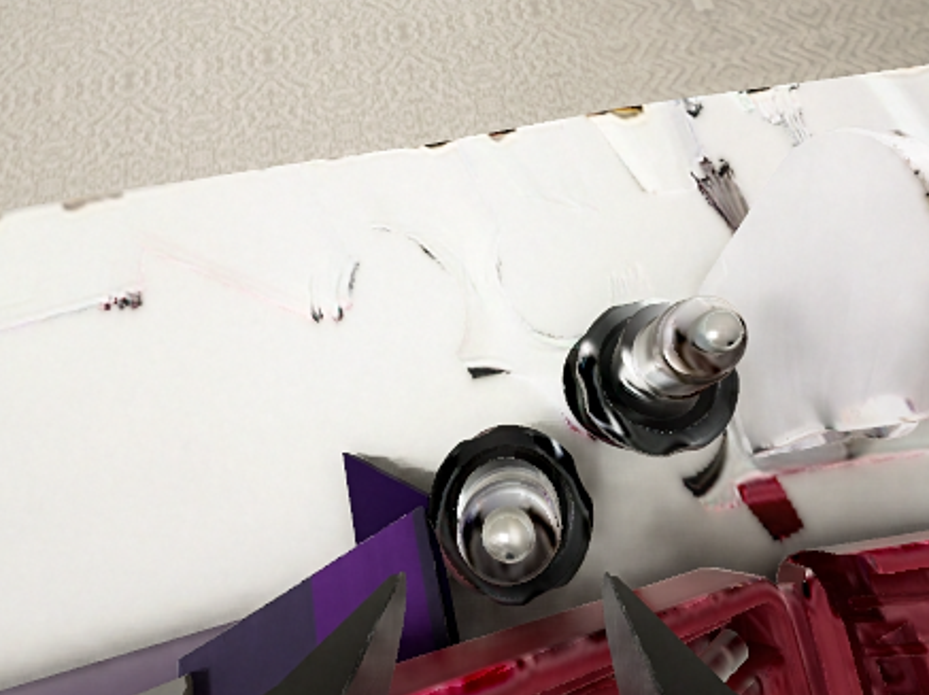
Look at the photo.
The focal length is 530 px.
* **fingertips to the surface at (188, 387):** left 10.6 cm, then up 0.5 cm, then forward 9.7 cm
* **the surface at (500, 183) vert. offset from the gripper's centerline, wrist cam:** up 7.6 cm
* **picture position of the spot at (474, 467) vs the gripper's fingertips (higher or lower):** higher
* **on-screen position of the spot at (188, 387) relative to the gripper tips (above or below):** above
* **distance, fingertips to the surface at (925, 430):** 16.4 cm
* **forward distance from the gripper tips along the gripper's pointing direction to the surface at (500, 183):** 12.5 cm
